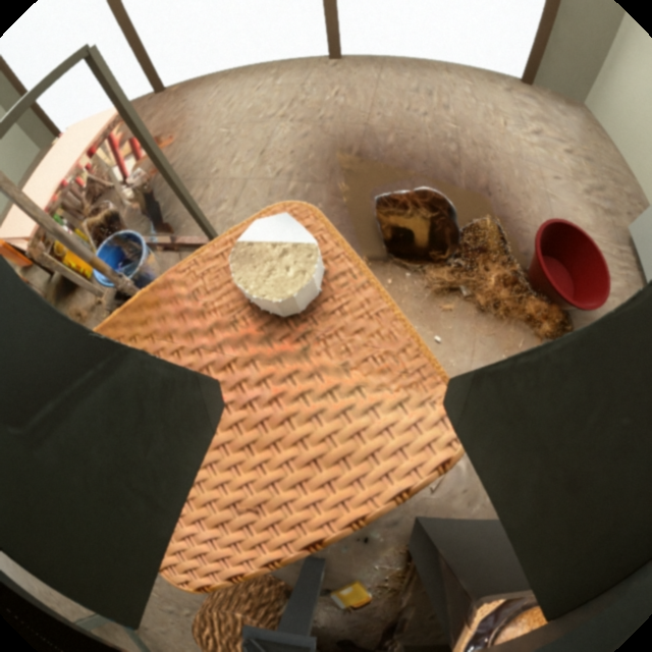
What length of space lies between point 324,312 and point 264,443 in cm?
10.6

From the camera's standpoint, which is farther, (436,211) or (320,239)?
(436,211)

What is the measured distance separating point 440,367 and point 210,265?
0.672ft

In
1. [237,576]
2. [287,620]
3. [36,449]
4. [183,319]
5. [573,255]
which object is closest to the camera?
[36,449]

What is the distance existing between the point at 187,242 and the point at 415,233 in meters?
0.74

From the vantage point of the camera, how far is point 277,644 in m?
0.22

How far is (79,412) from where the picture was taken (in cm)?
3.3

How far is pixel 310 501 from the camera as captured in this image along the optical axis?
18.3 centimetres

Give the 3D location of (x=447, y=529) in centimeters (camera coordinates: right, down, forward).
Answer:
(28.5, 47.6, 55.0)

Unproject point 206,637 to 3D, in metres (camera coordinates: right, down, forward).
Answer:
(-0.294, 0.765, 0.405)

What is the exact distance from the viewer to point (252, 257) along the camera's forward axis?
20.9 centimetres

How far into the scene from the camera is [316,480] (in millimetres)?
188

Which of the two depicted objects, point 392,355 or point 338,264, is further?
point 338,264

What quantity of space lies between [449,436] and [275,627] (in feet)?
2.30

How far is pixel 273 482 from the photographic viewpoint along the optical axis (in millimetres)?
190

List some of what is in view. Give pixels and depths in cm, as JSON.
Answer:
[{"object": "yellow packet", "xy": [355, 587], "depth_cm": 57.9}, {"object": "chunky rounded block", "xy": [272, 280], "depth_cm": 20.2}, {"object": "red basin", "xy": [584, 284], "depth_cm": 73.4}]

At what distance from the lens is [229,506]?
0.19 m

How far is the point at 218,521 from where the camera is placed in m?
0.18
